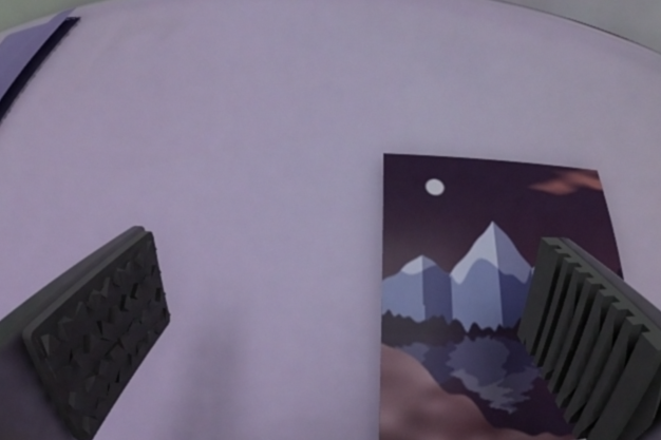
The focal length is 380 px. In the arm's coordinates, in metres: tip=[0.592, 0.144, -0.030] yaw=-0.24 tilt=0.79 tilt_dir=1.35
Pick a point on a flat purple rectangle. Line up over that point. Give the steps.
Flat purple rectangle: pixel (33, 43)
Where the gripper would land: (352, 325)
Error right in the picture ≈ -0.239 m
Error up in the picture ≈ 0.172 m
Picture right, in the arm's axes = (cos(yaw), sin(yaw)) = (cos(-0.24), sin(-0.24)) = (0.971, -0.238)
Picture up, in the arm's axes = (-sin(yaw), cos(yaw)) = (0.238, 0.971)
Move = error right · picture right + error up · picture up = -0.239 · (0.971, -0.238) + 0.172 · (0.238, 0.971) = (-0.191, 0.224) m
New position = tip + move = (0.592, 0.144) + (-0.191, 0.224) = (0.401, 0.368) m
Distance to move = √((-0.191)² + 0.224²) = 0.294 m
Lined up before moving (within 0.02 m)? 0.294 ≥ 0.02, so no
